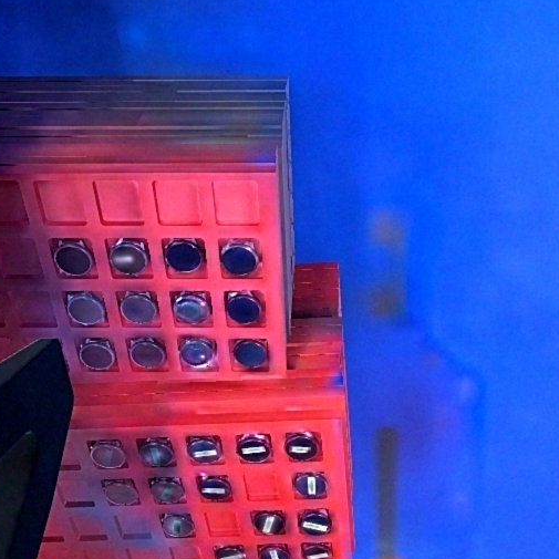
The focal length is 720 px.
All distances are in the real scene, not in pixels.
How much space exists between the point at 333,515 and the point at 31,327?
502 mm

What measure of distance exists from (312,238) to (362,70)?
30.4 cm

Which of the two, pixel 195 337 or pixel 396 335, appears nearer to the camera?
pixel 195 337

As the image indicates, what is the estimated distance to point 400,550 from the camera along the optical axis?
171.7cm

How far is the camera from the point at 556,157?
1.09 meters

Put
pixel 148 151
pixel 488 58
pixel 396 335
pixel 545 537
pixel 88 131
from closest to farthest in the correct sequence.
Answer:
pixel 148 151 < pixel 88 131 < pixel 488 58 < pixel 396 335 < pixel 545 537

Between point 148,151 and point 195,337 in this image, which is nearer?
point 148,151

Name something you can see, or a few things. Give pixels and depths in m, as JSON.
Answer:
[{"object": "watch", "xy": [134, 304], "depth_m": 0.928}]

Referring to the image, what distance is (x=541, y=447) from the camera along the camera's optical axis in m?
1.48

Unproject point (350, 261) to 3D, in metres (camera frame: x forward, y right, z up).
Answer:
(1.231, 0.122, 0.031)

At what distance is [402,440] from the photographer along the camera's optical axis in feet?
4.89

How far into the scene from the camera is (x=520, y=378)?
1.37 meters

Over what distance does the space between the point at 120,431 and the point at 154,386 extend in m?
0.07

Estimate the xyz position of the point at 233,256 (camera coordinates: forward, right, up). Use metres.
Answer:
(0.874, -0.056, 0.029)

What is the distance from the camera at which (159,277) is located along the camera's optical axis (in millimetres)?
905

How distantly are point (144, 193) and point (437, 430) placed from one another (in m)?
0.89

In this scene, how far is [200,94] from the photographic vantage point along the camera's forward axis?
1.00m

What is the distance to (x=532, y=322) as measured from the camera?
1.29 metres
